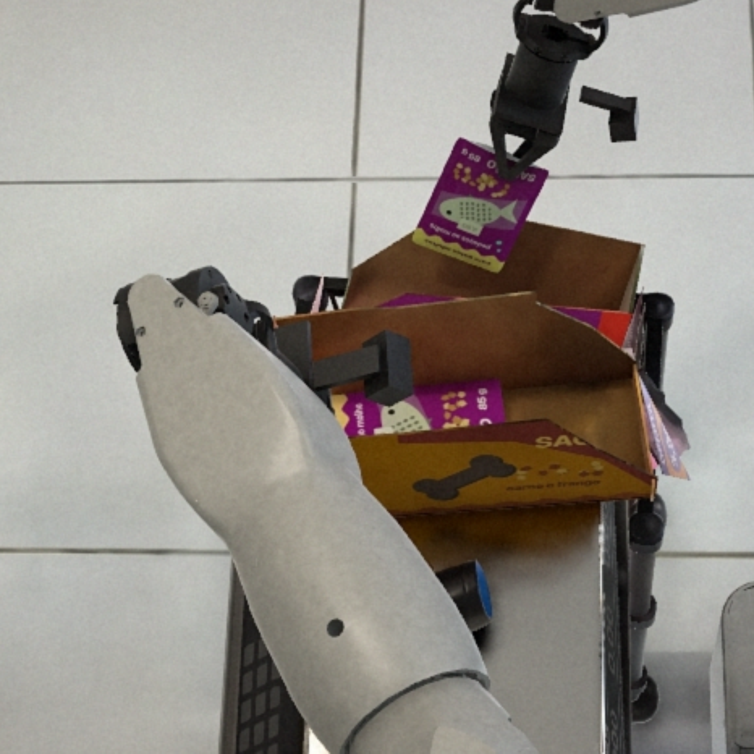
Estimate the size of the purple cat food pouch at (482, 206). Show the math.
Actual size ≈ 9.5 cm
Opposite edges: (435, 185), (522, 225)
Size in pixels = sqrt((522 - 435)^2 + (225 - 185)^2) = 96 px
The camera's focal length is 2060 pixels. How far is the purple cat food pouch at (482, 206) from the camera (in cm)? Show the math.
Depth = focal length * actual size / size in pixels = 2060 * 9.5 / 96 = 203.9 cm
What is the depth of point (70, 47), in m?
3.071
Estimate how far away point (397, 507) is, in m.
1.581
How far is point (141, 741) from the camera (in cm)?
256.7
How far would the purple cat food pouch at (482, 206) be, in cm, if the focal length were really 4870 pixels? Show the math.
Depth = focal length * actual size / size in pixels = 4870 * 9.5 / 96 = 481.9 cm
